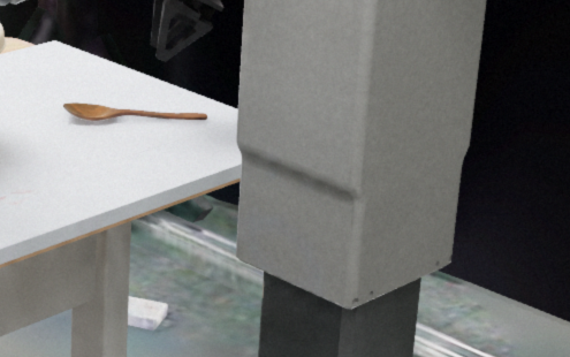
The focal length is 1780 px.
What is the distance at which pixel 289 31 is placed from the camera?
1.649 meters

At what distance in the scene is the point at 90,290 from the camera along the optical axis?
247.2cm

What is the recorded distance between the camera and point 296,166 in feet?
5.531

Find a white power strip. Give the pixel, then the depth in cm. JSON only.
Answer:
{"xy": [139, 316], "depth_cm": 322.4}

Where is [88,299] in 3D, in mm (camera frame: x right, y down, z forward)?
(-275, 169, 2475)

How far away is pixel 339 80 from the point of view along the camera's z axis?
1.622 meters

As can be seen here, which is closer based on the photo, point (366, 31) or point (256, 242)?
point (366, 31)

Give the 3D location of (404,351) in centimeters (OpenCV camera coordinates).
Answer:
(12.3, 17.8, 182.7)

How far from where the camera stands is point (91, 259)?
2455mm

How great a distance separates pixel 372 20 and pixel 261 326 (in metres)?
0.387

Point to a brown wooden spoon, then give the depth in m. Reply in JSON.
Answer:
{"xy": [74, 108], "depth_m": 2.297}

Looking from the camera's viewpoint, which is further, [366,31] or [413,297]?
[413,297]

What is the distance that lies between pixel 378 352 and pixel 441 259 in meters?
0.113

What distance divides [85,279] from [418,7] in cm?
96.5

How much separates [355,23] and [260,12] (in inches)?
4.52

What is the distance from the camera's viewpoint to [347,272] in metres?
1.689

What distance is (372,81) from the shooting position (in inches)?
63.44

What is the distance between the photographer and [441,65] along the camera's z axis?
1.687 meters

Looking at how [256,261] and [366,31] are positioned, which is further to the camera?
[256,261]
